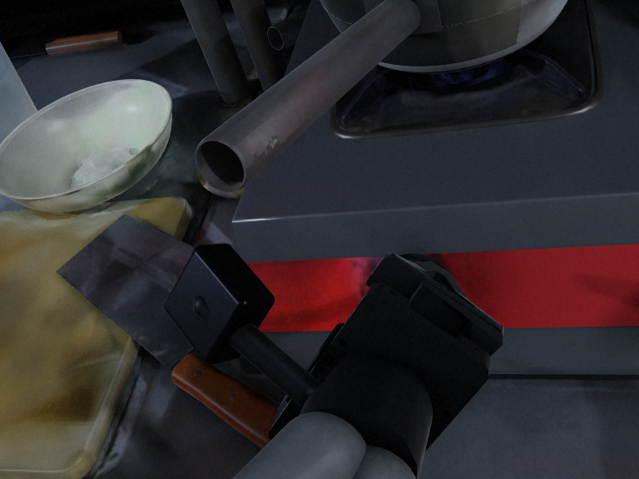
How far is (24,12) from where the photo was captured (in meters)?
1.261

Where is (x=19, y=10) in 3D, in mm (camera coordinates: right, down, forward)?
(-521, -398, 1259)

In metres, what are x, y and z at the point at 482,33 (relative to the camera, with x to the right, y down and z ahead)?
(0.103, -0.130, 0.459)

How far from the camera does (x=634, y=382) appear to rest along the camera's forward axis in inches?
18.60

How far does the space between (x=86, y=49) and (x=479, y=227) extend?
795 millimetres

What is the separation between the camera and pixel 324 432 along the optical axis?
280 mm

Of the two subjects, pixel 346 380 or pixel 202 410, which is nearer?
pixel 346 380

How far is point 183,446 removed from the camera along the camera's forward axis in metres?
0.530

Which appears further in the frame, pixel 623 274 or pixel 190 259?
pixel 623 274

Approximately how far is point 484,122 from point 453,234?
0.090 meters

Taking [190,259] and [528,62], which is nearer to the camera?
[190,259]

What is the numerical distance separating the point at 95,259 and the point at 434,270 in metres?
0.386

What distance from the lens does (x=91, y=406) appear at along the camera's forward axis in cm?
55.7

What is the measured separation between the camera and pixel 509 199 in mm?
439

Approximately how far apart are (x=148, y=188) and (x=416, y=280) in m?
0.493

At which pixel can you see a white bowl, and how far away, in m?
[75, 125], 0.849 m

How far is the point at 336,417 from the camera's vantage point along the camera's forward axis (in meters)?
0.289

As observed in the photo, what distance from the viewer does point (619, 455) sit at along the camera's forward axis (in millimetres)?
442
